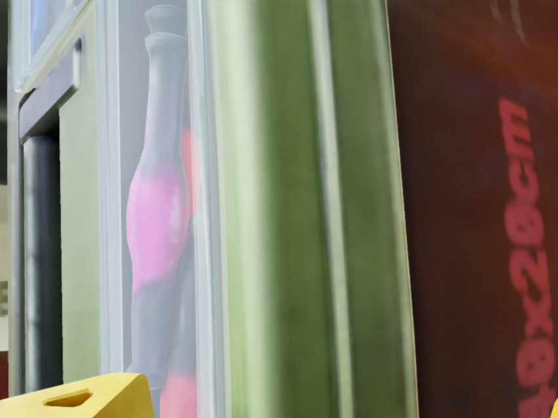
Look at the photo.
The arm's lateral step to align the jaws with the surface at (294, 326) is 1.0cm to the left.
Relative to the gripper, the surface at (294, 249) is on the left.
To grasp the surface at (14, 241), the jaws have to slide left.
Along the tool axis, the surface at (14, 241) sits beyond the tool tip by 13.0cm.
For the fingertips to be even with the surface at (294, 249), the arm must advance 2.3cm.
